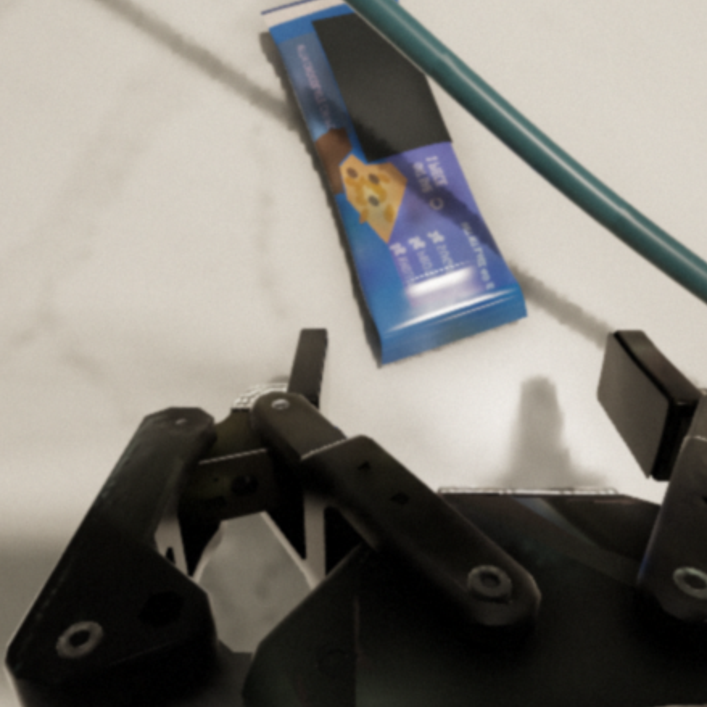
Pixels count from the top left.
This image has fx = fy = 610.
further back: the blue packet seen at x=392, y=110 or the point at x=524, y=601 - the blue packet seen at x=392, y=110
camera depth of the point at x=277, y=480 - 11.9 cm
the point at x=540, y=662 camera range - 7.1 cm
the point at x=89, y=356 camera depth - 20.2 cm
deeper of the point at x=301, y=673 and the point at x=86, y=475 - the point at x=86, y=475
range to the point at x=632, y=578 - 8.3 cm
